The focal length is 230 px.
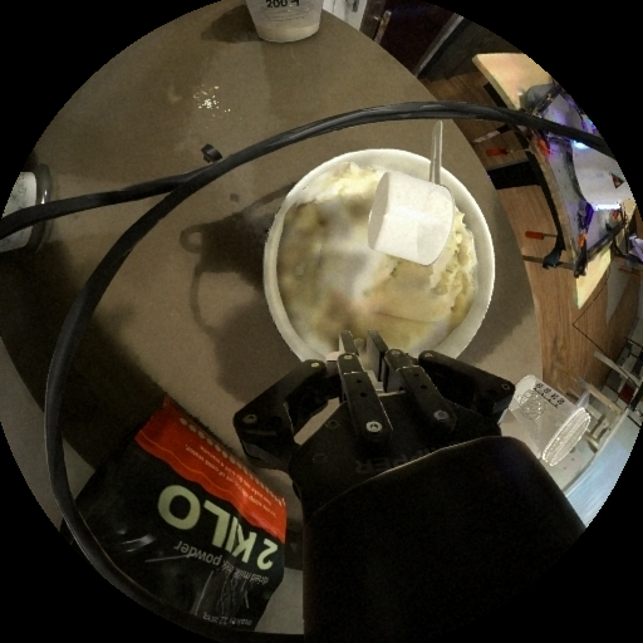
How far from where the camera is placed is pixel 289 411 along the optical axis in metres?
0.11

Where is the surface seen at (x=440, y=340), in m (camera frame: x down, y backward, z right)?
(0.016, -0.174, 0.098)

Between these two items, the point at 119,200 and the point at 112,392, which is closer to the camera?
the point at 119,200

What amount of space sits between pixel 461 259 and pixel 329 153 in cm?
14.1

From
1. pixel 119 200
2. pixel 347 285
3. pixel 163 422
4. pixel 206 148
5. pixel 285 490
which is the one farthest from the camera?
pixel 285 490

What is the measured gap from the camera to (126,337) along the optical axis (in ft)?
0.70

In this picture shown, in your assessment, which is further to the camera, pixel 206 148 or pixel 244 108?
pixel 244 108

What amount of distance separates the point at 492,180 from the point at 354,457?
786 mm

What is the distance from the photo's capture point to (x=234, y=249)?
0.19 meters

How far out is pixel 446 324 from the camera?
0.559 ft

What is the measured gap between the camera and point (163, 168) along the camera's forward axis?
0.16 meters

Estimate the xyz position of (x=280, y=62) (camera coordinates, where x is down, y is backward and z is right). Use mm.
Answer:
(-259, -123, -41)

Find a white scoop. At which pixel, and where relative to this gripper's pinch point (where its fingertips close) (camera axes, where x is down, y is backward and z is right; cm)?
[398,229], offset (-5.8, 7.5, 0.8)

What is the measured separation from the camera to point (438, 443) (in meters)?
0.07

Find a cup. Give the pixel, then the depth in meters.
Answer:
(545, 406), 0.197 meters

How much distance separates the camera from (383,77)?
0.13 meters

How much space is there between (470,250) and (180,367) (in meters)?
0.31

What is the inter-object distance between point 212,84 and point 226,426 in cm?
39.9

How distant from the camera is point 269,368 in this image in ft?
0.76
